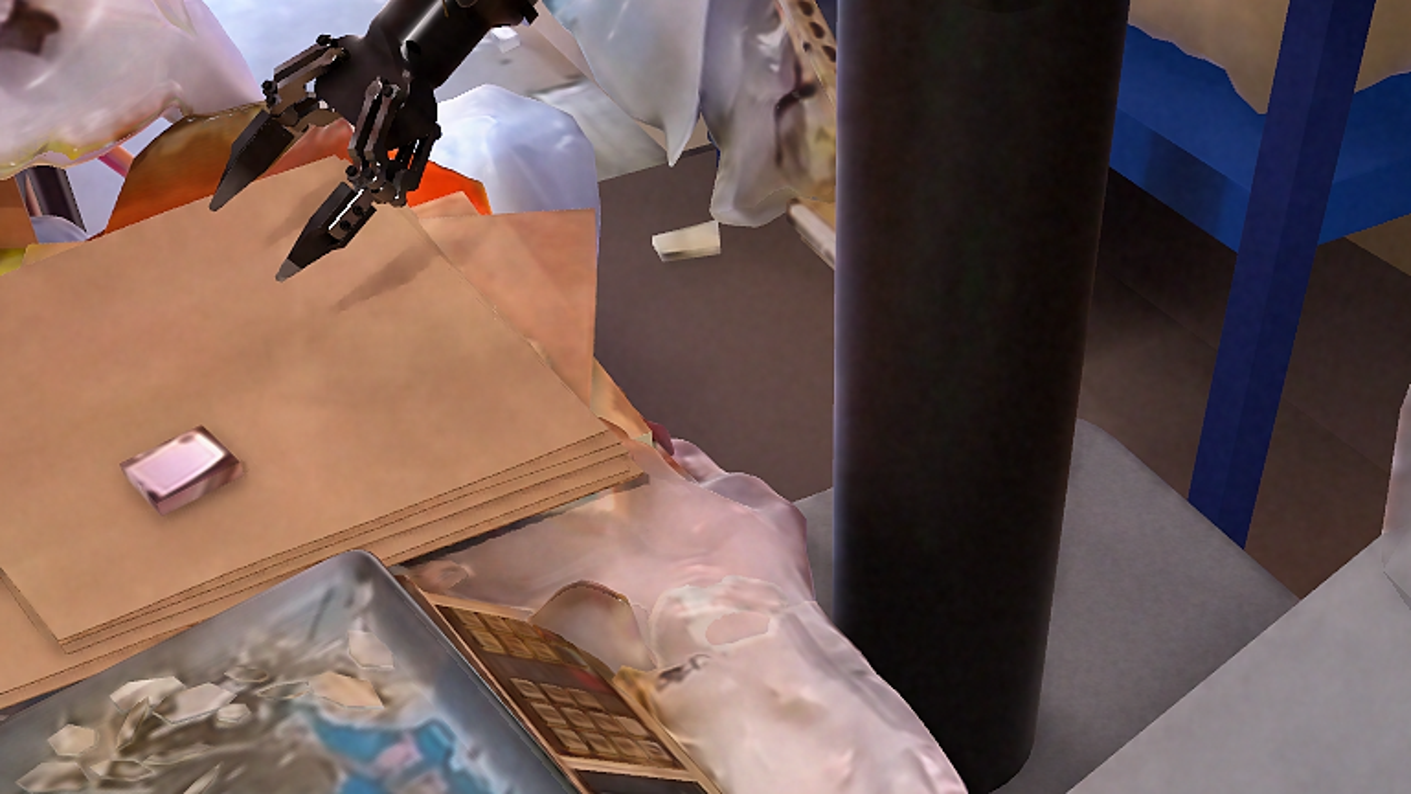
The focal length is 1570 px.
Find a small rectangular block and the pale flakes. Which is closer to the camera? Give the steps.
Small rectangular block: pixel (173, 471), depth ~ 77.8 cm
Pale flakes: pixel (177, 703), depth ~ 60.8 cm
Depths: 60.8 < 77.8
Closer to the camera: pale flakes
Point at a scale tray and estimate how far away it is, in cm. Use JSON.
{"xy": [421, 747], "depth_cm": 58.3}
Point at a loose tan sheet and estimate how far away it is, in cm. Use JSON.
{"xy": [526, 272], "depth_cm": 94.2}
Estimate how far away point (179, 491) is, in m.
0.765
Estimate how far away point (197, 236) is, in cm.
97.2
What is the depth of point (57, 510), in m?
0.772
